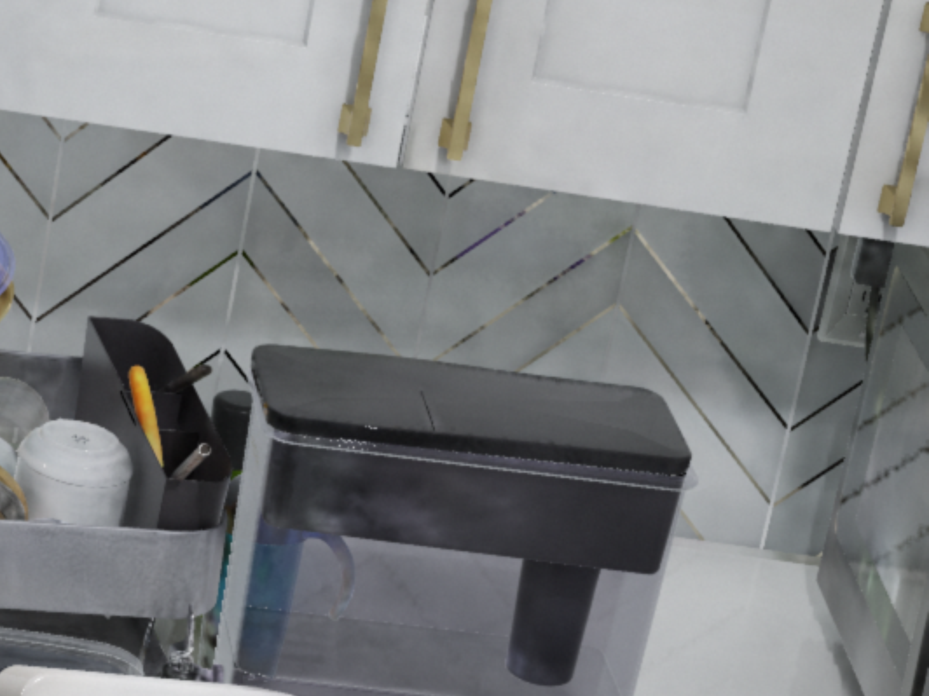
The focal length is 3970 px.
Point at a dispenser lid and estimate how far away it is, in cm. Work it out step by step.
Pixel: (512, 410)
Edge pixels: (255, 385), (680, 431)
Apparent size = √((680 - 255)² + (431 - 385)²) = 427 px
Actual size ≈ 28.5 cm
Depth = focal length × actual size / apparent size = 3970 × 28.5 / 427 = 265.0 cm
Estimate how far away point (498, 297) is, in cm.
306.3
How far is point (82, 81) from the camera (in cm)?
265.2
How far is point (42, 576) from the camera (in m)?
2.639
